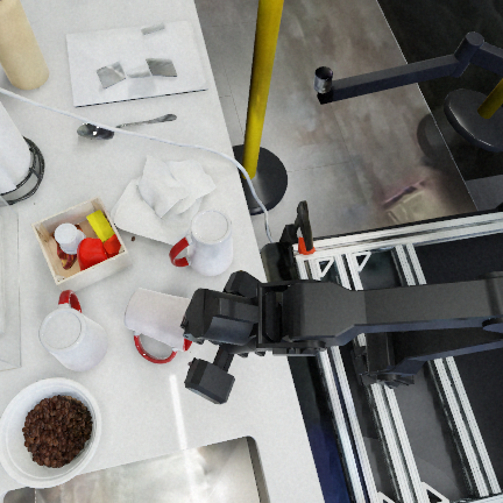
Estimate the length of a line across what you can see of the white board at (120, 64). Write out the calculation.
Real span: about 29.9 cm
Edges: (70, 71), (198, 54)
Span in pixels = sqrt((198 - 70)^2 + (71 - 54)^2) = 129 px
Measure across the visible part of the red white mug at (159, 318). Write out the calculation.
Real span: about 12.1 cm
Edges: (150, 361), (165, 294)
Span in pixels = sqrt((165 - 150)^2 + (361 - 294)^2) = 69 px
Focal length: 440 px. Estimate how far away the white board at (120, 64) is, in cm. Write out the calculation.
Depth = focal length * real span / span in pixels = 440 * 29.9 / 129 = 102.0 cm
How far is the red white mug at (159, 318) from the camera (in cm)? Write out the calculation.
Depth = focal length * real span / span in pixels = 440 * 12.1 / 69 = 77.2 cm
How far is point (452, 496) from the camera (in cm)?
74.8
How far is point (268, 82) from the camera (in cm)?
134.8
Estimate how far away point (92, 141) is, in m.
0.947
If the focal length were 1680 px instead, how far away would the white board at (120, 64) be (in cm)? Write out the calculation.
Depth = focal length * real span / span in pixels = 1680 * 29.9 / 129 = 389.4 cm
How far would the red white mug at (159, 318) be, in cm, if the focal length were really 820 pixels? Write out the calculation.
Depth = focal length * real span / span in pixels = 820 * 12.1 / 69 = 143.8 cm
